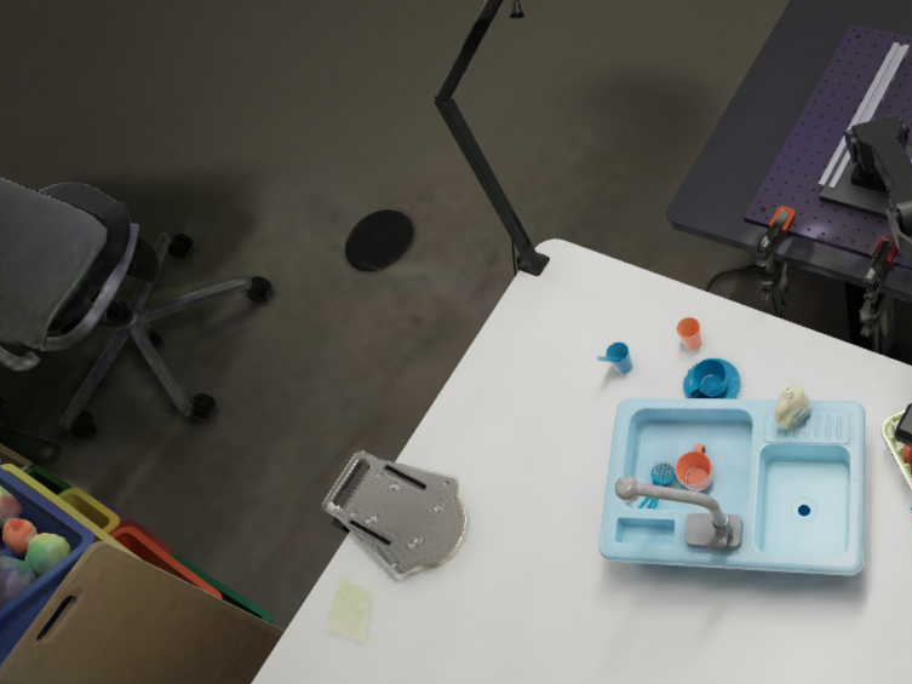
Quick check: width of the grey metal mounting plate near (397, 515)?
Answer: 0.17 m
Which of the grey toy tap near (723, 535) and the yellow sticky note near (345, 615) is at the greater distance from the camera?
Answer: the yellow sticky note
